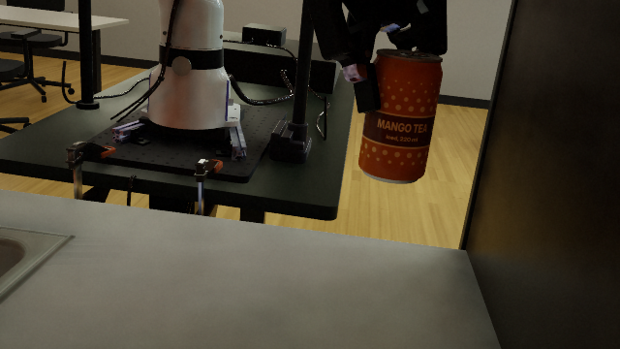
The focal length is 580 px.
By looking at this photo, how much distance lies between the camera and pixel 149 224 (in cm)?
80.1

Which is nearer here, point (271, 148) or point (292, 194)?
point (292, 194)

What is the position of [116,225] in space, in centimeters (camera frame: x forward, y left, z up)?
(78.8, 26.5, -7.0)

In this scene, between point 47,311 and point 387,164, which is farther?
point 47,311

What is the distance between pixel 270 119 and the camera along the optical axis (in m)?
1.27

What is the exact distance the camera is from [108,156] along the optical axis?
957 millimetres

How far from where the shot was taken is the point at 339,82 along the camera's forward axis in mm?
1801

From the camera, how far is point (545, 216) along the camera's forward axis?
525mm

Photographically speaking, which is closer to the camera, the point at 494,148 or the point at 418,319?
the point at 418,319

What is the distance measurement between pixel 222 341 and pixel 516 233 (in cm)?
32.3

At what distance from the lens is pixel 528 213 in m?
0.57

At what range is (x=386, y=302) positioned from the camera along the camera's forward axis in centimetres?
66.9

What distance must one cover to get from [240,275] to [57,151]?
19.03 inches

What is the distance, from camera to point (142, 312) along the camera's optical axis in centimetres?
60.4

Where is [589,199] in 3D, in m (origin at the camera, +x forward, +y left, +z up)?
(0.438, -0.213, -0.019)

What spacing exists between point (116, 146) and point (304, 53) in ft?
1.22

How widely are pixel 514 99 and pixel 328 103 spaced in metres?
0.86
